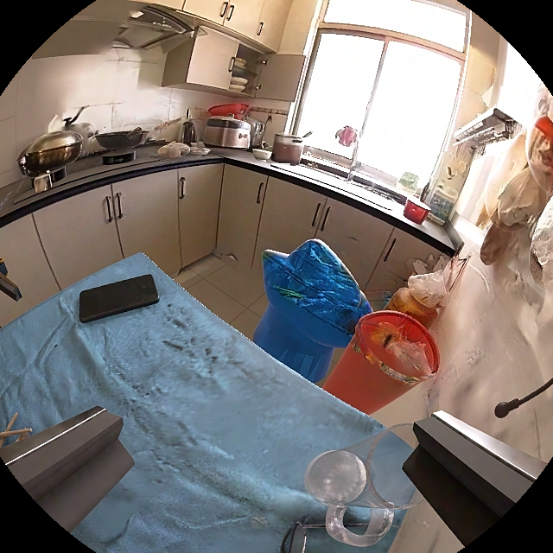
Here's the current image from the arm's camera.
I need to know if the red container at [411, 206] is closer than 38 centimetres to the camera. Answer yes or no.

no

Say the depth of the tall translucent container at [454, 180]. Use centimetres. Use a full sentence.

The estimated depth of the tall translucent container at [454, 180] from the camera is 94.9 centimetres.

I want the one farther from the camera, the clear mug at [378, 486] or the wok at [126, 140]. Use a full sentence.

When the clear mug at [378, 486] and the wok at [126, 140] are compared by camera distance, the farther is the wok.

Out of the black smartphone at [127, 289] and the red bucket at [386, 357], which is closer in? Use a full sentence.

Of the black smartphone at [127, 289] and the red bucket at [386, 357], the lower depth value goes to the black smartphone.

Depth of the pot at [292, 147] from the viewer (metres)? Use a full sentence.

In camera coordinates, the pot at [292, 147] has a depth of 1.385 metres.

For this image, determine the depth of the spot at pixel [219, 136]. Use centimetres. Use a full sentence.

The camera sees the spot at pixel [219, 136] at a depth of 123.1 centimetres.

